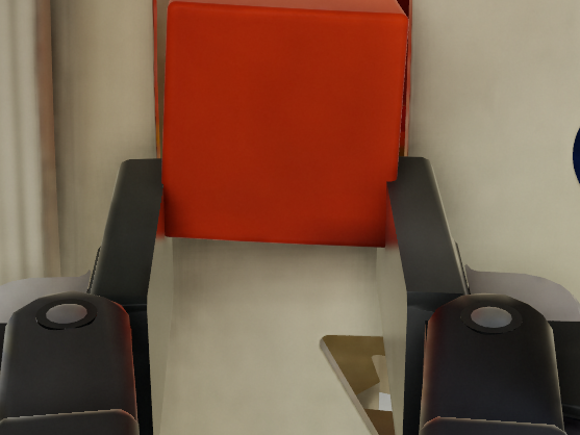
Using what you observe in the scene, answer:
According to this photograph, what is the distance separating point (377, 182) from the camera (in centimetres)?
15.7

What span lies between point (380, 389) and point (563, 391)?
0.18m

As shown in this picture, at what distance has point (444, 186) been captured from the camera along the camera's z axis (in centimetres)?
18.0

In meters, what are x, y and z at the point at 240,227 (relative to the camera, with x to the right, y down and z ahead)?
(-0.006, 0.001, 0.159)

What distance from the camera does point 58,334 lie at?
0.12 m

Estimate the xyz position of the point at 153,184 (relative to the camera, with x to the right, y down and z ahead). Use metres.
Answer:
(-0.017, -0.004, 0.157)

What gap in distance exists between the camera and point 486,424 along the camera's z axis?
104 millimetres

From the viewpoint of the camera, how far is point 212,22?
0.15 meters

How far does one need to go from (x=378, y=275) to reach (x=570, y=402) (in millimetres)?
52

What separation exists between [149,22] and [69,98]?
15 millimetres

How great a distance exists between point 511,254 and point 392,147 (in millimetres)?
36

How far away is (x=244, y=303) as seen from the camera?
0.18 m

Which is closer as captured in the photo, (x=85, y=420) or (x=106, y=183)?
(x=85, y=420)

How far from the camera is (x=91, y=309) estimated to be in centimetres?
12.6

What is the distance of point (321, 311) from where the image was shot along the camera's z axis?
0.610 ft

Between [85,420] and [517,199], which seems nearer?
[85,420]
